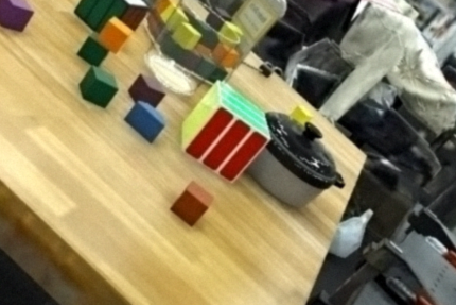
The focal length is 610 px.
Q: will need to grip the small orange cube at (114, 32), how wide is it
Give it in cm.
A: 2.7 cm or so.
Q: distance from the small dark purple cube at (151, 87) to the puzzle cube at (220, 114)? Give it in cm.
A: They're about 8.4 cm apart.
